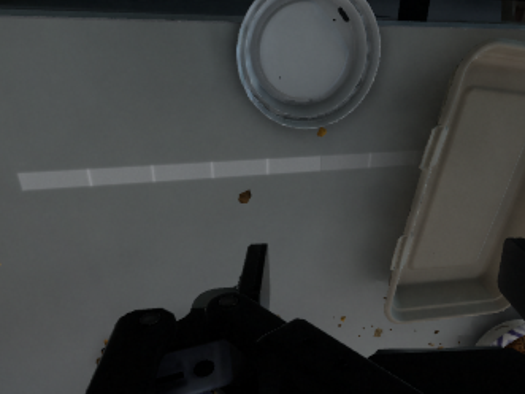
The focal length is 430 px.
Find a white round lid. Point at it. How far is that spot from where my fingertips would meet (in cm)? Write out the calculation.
Where the fingertips would meet: pixel (380, 248), depth ≈ 17.1 cm
White round lid: pixel (310, 65), depth ≈ 28.7 cm
Forward = object depth − fingertip depth = 28.7 − 17.1 = 11.6 cm
Right of the fingertips ≈ -2.8 cm
Down from the fingertips ≈ -11.2 cm
Straight-line distance = √(forward² + right² + down²) = √(11.6² + (-2.8)² + (-11.2)²) = 16.4 cm
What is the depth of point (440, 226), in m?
0.36
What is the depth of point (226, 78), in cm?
27.9
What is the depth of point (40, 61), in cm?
24.7
